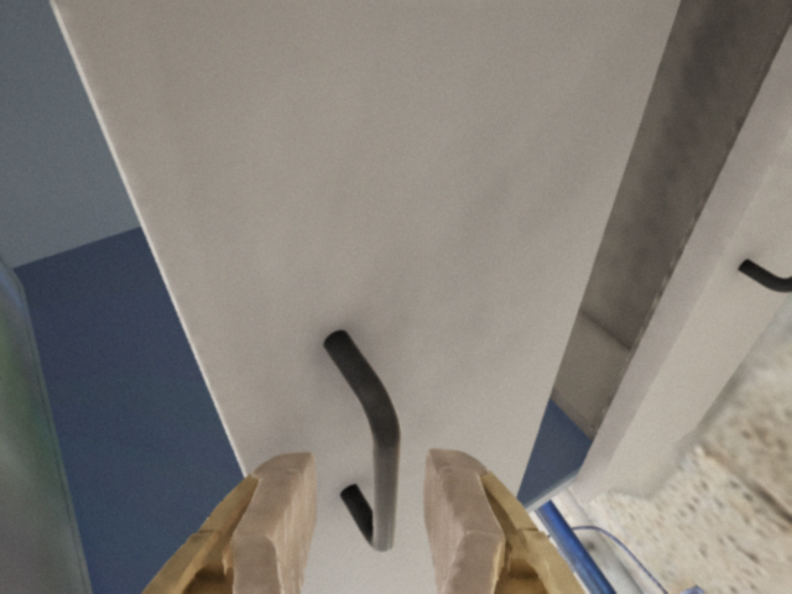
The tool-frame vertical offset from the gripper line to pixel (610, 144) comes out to 0.099 m up.
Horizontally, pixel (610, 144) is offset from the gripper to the right.
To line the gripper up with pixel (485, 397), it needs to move 0.044 m to the right.
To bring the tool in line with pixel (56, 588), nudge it left.
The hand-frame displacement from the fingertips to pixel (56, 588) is 0.197 m to the left, 0.160 m down and 0.135 m forward.
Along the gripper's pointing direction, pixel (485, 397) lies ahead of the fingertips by 0.067 m.
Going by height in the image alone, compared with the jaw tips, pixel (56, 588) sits lower.
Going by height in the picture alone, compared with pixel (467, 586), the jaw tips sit higher.
